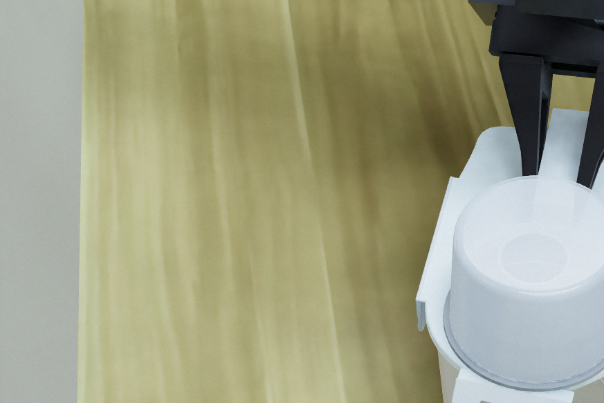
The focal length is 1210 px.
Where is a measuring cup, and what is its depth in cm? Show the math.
Position in the image: (506, 275)
Endpoints: (535, 175), (535, 391)
Size in pixels = 391 − 175 = 216 px
Real size ≈ 9.6 cm
Distance = focal length × real size ÷ size in pixels = 1210 × 9.6 ÷ 216 = 53.8 cm
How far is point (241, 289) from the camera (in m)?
0.80
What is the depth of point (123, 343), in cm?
78.1
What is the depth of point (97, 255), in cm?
83.2
